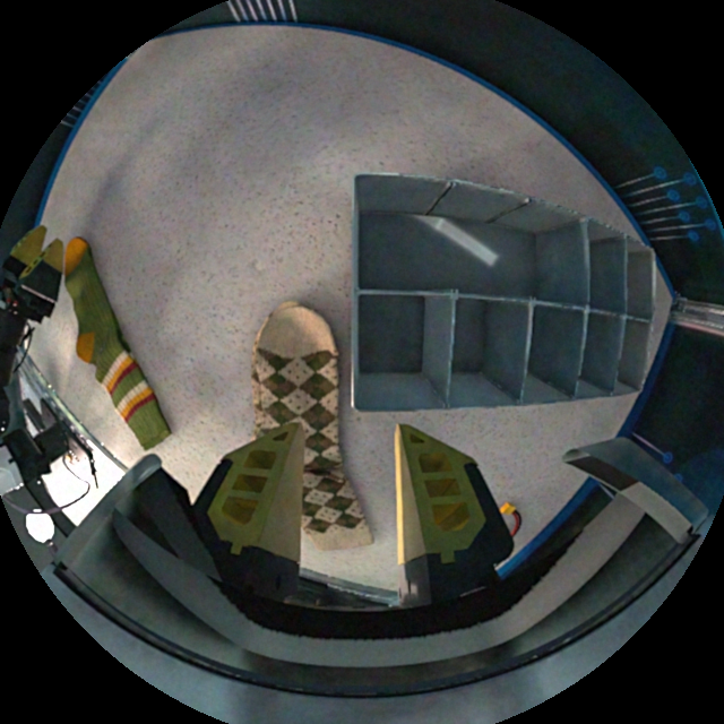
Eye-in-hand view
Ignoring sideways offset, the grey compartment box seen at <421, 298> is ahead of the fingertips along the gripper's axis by 14 cm.
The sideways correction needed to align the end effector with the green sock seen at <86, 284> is 36 cm left.
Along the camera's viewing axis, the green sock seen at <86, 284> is 21 cm out.
